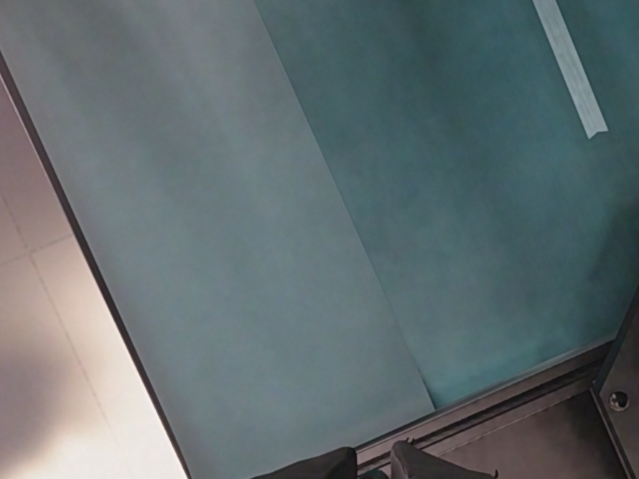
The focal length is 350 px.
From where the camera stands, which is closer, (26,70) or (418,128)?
(418,128)

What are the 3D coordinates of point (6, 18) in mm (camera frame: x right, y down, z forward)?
(-166, -121, 213)

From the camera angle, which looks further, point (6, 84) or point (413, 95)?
point (6, 84)

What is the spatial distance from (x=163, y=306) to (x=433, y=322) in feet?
0.496

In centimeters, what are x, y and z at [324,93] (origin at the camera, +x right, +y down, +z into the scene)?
(0.5, -8.1, 19.1)

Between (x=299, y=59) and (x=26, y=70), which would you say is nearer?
(x=299, y=59)

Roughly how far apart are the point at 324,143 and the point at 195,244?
91mm

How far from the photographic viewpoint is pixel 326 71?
19.1 cm

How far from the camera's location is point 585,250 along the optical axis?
0.175m

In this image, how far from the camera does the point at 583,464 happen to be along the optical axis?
18.7 cm

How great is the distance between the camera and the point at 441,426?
0.177m

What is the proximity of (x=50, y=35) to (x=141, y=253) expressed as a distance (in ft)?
0.420

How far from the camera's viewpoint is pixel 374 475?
0.072 m

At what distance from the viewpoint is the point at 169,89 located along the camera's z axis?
0.666ft

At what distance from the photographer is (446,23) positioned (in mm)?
180

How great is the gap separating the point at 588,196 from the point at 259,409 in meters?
0.221

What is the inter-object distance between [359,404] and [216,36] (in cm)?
21.9

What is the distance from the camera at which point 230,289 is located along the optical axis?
0.204m

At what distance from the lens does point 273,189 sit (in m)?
0.198

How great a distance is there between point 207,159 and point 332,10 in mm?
107

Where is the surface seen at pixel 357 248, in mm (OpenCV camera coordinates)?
(23, 5, 193)
